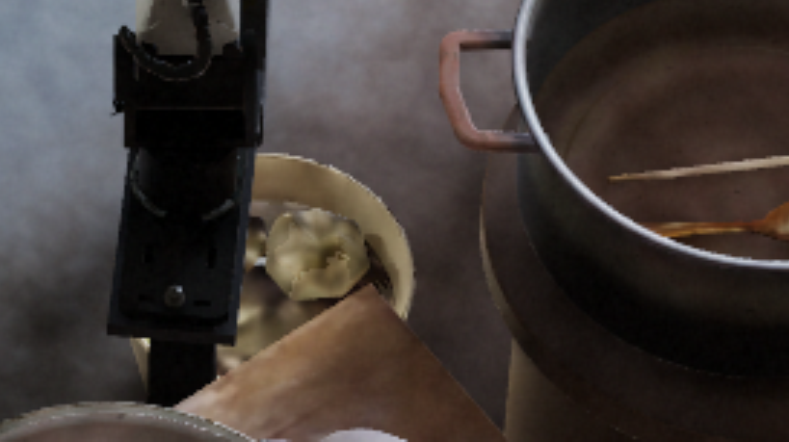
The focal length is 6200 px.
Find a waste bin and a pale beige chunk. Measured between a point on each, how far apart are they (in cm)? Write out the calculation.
Waste bin: pixel (385, 235), depth ≈ 439.4 cm
Pale beige chunk: pixel (325, 252), depth ≈ 437.4 cm
Difference across the image ≈ 4.6 cm
Depth difference = 439.4 − 437.4 = 2.0 cm
Total distance = √(difference across the image² + depth difference²) = √(4.6² + 2.0²) = 5.0 cm
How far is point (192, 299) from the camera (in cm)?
385.6
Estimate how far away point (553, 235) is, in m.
3.881
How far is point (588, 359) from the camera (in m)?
3.915
